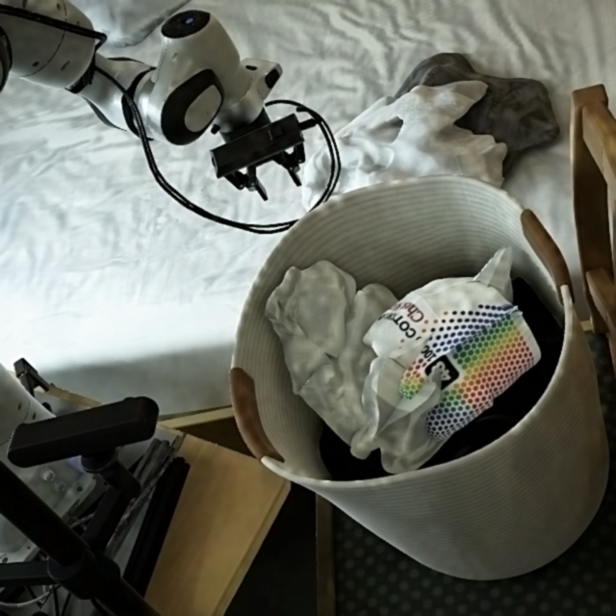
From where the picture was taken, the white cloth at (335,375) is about one hundred forty-four centimetres away.
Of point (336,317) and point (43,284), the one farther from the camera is point (43,284).
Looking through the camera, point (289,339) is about one hundred forty-six centimetres away.
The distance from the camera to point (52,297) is two hundred six centimetres.
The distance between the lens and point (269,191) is two hundred four centimetres.
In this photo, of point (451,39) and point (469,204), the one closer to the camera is point (469,204).
